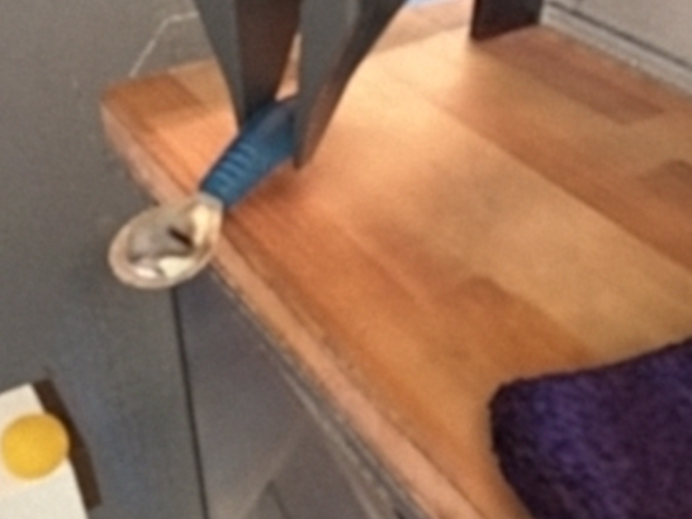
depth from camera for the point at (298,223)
12.9 inches
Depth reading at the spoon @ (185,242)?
11.8 inches
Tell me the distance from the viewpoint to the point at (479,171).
14.2 inches
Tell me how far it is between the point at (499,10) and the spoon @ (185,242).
9.8 inches
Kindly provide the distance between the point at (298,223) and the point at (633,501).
6.4 inches
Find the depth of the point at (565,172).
14.2 inches
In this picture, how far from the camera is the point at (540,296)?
11.7 inches
